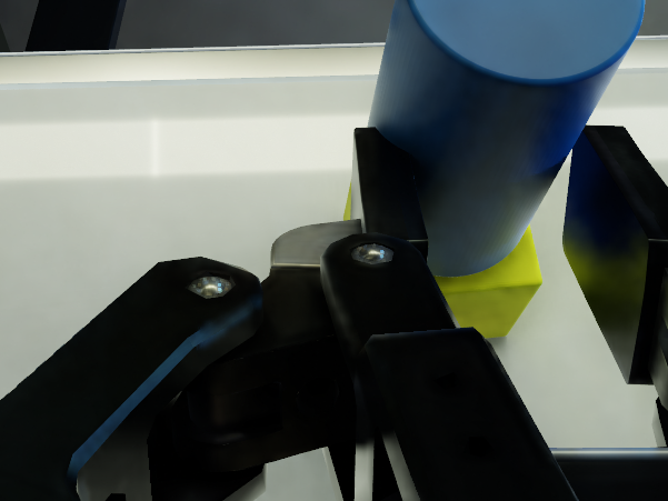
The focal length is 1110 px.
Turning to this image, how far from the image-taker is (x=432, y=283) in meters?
0.119

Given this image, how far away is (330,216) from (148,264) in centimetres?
3.7

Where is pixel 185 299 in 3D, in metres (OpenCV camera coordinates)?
(-0.016, 0.005, 0.116)

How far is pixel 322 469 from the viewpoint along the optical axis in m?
0.200

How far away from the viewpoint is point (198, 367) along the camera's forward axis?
0.366 feet

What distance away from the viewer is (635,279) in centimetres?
14.1

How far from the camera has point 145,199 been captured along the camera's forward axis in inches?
8.60

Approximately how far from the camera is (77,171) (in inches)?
8.65

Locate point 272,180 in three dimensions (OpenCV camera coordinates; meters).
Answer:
(-0.012, -0.014, 0.222)

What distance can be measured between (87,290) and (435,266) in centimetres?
7.0

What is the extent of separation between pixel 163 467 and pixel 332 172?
0.107 metres

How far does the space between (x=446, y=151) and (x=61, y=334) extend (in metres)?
0.092

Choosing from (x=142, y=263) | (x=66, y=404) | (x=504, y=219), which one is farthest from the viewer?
(x=142, y=263)

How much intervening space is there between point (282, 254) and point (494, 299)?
66 millimetres

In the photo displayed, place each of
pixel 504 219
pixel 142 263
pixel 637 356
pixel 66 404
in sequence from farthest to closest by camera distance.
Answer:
pixel 142 263 > pixel 504 219 > pixel 637 356 > pixel 66 404

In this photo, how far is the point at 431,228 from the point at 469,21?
44 mm

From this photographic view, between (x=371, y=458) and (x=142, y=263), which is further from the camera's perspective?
(x=142, y=263)

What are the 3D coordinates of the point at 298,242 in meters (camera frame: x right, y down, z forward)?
(-0.004, -0.001, 0.138)

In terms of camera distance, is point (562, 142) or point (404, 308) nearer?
point (404, 308)

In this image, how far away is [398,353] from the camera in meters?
0.100

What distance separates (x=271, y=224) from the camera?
0.218 meters

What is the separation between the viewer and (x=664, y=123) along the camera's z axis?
0.235m

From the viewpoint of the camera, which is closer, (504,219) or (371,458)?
(371,458)
